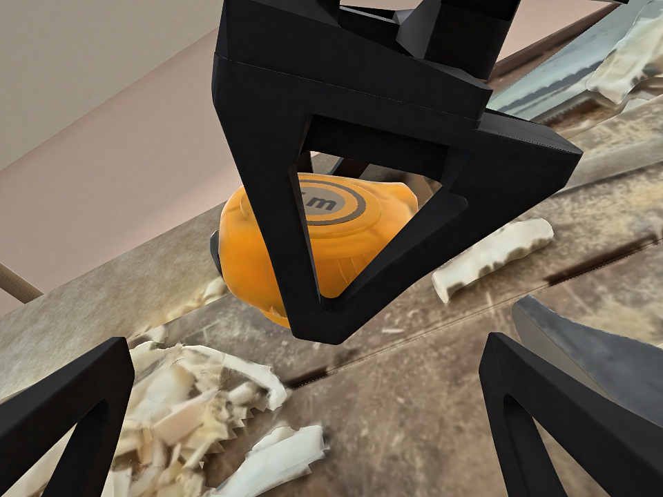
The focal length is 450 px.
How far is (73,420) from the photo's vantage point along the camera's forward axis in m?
0.086

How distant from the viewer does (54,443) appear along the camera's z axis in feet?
0.262

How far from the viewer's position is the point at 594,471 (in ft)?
0.235

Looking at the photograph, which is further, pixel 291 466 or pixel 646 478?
pixel 291 466

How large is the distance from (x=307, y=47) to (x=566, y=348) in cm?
19.0

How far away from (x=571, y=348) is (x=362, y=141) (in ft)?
0.553

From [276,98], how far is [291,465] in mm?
262

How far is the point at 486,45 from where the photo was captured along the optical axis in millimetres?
114

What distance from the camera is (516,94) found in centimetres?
48.6

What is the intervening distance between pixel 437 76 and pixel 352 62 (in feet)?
0.045

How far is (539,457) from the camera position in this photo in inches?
3.78

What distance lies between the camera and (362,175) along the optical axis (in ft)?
1.513

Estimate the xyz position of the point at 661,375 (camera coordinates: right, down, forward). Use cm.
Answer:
(13.2, 5.1, 18.1)

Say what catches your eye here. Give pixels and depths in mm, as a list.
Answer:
- long white shaving (248, 482): 283 mm
- thin curled shaving (248, 368): 344 mm
- wood shaving (642, 51): 420 mm

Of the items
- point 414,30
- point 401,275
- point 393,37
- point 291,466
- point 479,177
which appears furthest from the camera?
point 291,466

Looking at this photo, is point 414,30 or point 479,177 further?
point 414,30

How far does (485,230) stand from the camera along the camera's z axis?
0.307ft

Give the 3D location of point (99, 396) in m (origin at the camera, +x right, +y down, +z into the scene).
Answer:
(-0.050, 0.032, 0.095)
